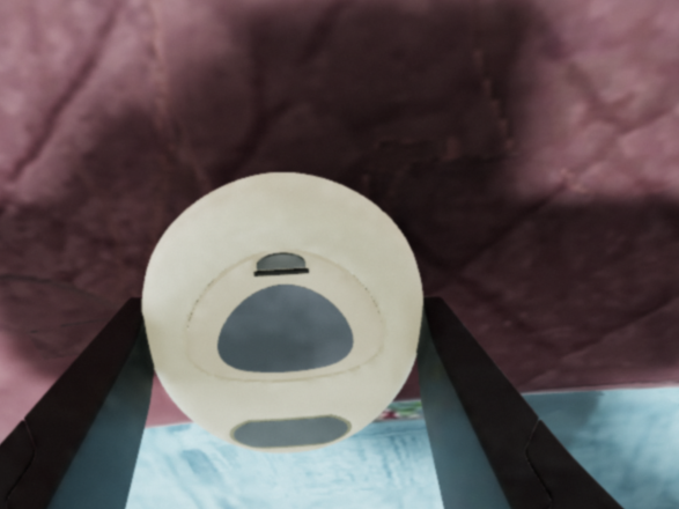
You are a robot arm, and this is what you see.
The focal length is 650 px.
Nearer to camera: point <126, 166>, or the white rounded casing near <297, 310>?
Answer: The white rounded casing near <297, 310> sits closer.
Please tell me the depth of point <561, 496> as seen from the camera. Roughly is fine.
Answer: It's about 9 cm away.
In this photo, does point <221, 51> lie less than 20 cm from the point the shot was taken from?
Answer: yes
point <359, 279> or point <53, 206> nearer to camera
Answer: point <359, 279>
Is the gap between the camera and point <508, 109> smaller than 30 cm?
Answer: yes
What's the length of the vector from point <390, 160> to point <53, 206>? Roughly is fine.
Answer: Approximately 8 cm.
What's the depth of point <390, 160> in this frame? Roughly is fine.
Answer: 15 cm or so.
